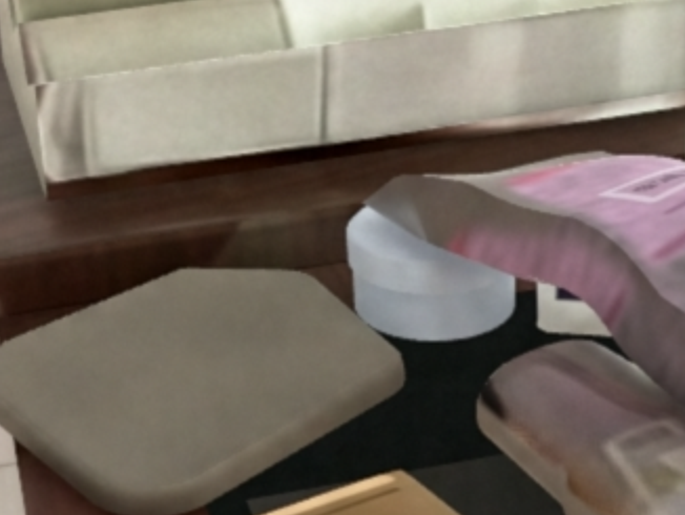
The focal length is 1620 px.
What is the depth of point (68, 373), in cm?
50.4
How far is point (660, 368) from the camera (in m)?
0.40
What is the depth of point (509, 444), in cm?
43.3
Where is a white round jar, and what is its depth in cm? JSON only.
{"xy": [406, 316], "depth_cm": 52.4}
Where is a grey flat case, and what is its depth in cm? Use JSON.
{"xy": [129, 394], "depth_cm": 48.8}
